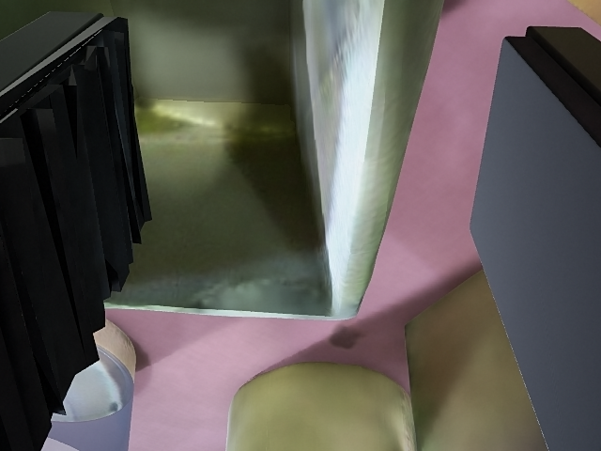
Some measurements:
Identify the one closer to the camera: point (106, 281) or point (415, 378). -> point (106, 281)
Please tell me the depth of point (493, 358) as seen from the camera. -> approximately 0.180 meters
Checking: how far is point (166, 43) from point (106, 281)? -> approximately 0.081 meters
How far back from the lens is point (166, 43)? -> approximately 0.141 meters
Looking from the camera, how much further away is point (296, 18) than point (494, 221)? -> approximately 0.046 meters
